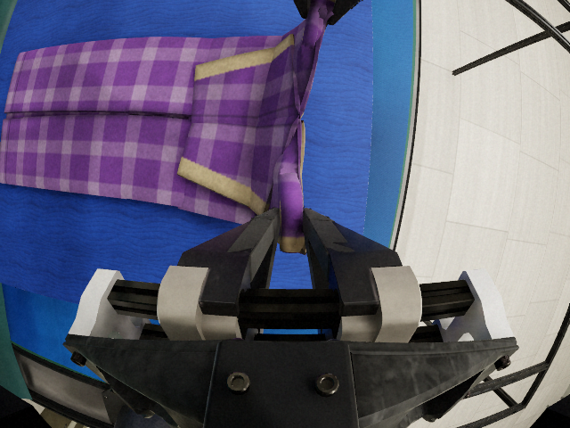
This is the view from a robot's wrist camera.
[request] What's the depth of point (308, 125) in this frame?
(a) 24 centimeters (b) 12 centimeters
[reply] a
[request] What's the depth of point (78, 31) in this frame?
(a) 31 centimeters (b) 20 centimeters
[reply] b
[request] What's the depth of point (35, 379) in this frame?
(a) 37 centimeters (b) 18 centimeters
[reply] a
